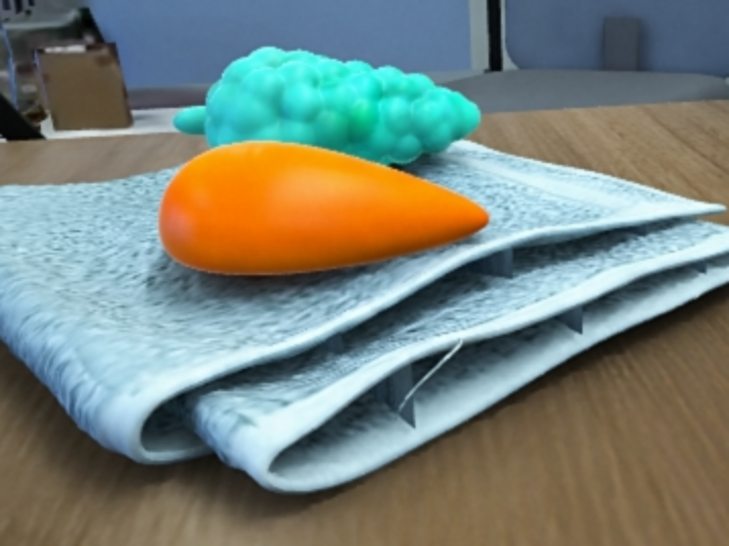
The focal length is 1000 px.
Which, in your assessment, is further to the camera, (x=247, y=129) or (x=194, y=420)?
(x=247, y=129)

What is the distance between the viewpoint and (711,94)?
1.642 meters

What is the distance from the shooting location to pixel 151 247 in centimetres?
25.0

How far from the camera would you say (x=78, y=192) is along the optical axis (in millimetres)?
309

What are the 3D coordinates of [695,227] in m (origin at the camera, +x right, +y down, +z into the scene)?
(0.086, -0.012, 0.253)

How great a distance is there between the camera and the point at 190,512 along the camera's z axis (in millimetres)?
172

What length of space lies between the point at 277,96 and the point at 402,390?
127mm

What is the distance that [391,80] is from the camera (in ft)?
0.963

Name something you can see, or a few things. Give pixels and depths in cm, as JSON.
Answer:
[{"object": "orange toy carrot", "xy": [375, 204], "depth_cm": 21.8}, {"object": "light blue cloth", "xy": [330, 355], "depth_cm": 20.0}]

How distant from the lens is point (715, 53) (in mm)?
1765

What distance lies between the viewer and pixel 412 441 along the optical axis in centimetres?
18.2

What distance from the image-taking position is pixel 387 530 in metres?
0.161

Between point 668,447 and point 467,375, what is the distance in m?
0.042

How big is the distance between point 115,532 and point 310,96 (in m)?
0.149

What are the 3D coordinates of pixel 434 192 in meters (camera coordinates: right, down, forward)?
(0.016, -0.018, 0.225)

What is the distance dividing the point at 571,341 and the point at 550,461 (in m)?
0.038
